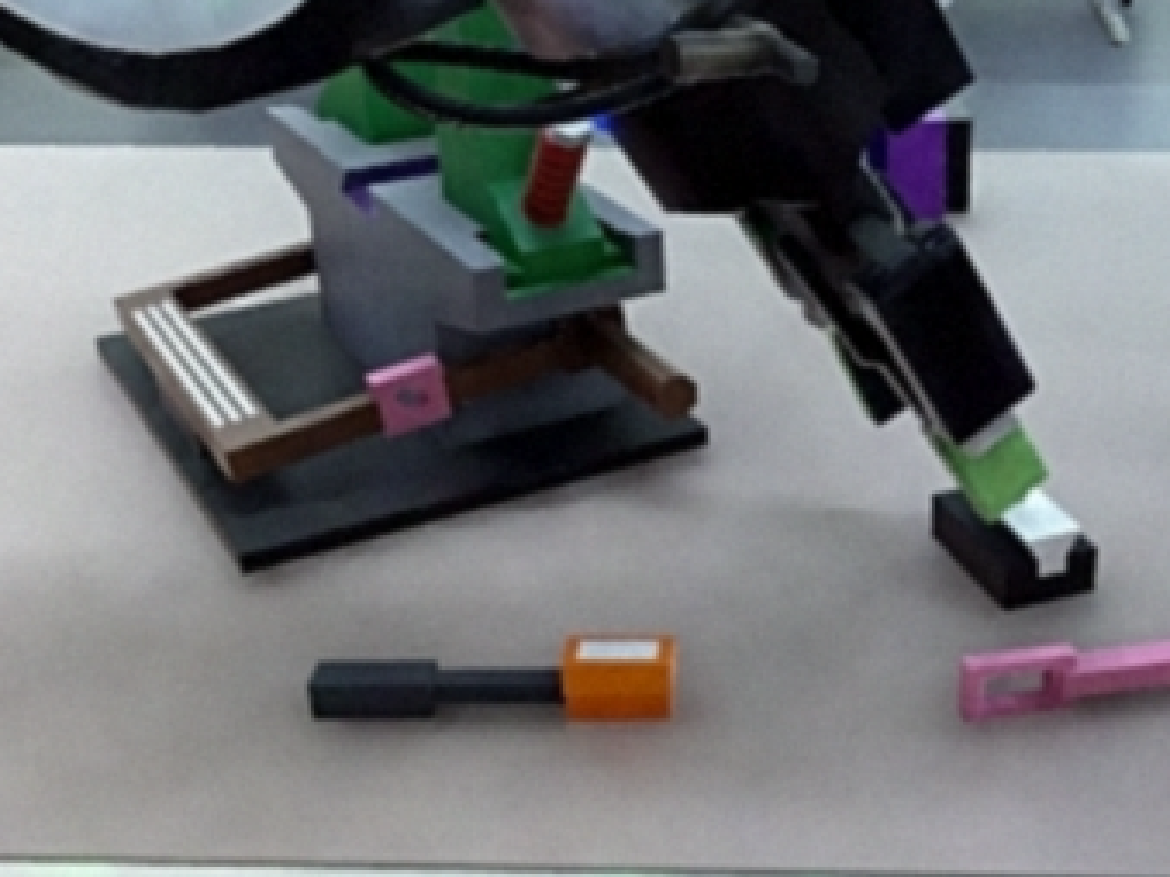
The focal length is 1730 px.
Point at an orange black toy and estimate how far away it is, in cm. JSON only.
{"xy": [647, 661], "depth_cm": 47.7}
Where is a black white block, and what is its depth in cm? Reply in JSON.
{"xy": [1047, 540], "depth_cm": 52.8}
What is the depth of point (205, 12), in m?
0.34
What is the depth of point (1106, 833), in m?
0.44
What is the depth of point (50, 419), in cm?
66.2
